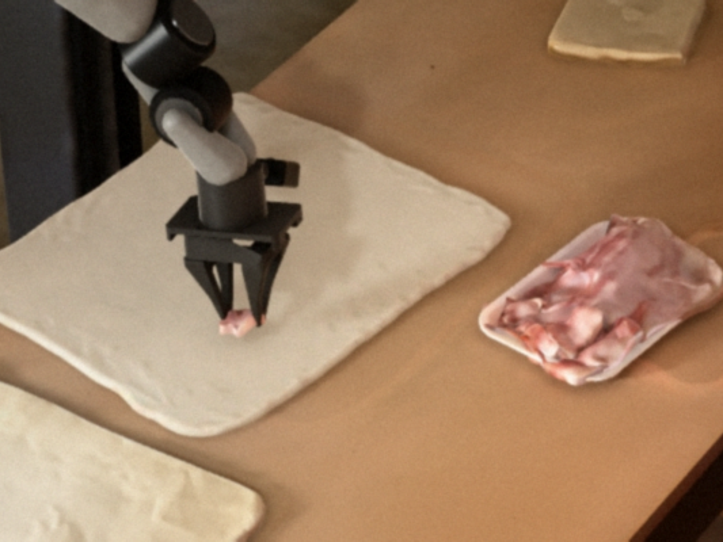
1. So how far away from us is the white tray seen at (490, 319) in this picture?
2.90m
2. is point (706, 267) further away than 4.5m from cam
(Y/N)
N
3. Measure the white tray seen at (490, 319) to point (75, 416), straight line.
0.37m
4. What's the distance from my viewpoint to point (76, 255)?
2.99m
